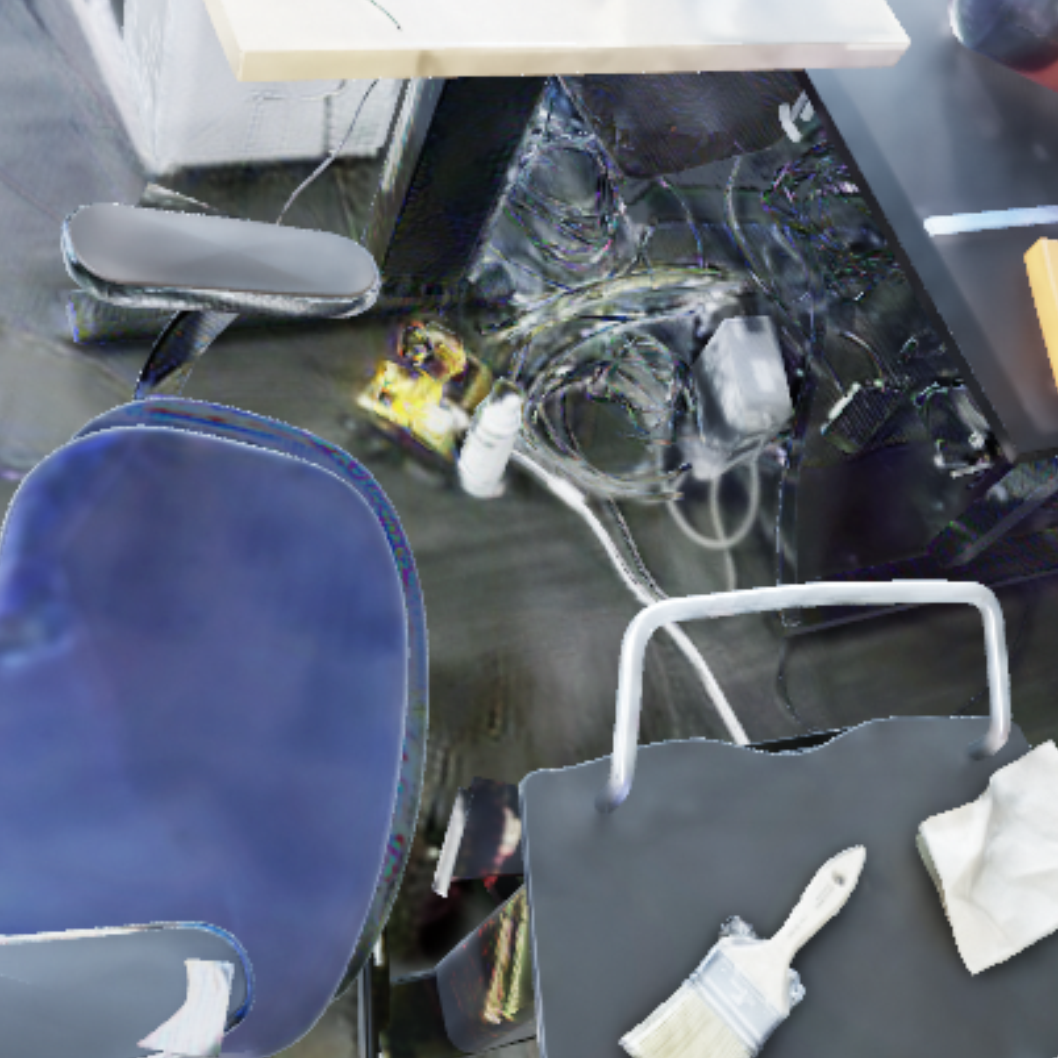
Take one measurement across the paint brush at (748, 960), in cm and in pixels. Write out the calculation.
True span ≈ 6.2 cm
Endpoints: (718, 934), (797, 1004)
Apparent span = √((797 - 718)² + (1004 - 934)²) = 106 px
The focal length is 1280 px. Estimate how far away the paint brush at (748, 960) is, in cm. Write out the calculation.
Distance from the camera = focal length × true span / apparent span = 1280 × 6.2 / 106 = 74.9 cm
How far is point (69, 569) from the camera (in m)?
0.942
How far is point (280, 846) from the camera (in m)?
0.899
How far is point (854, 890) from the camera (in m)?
0.823
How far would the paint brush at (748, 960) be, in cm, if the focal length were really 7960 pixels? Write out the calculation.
Distance from the camera = focal length × true span / apparent span = 7960 × 6.2 / 106 = 465.6 cm
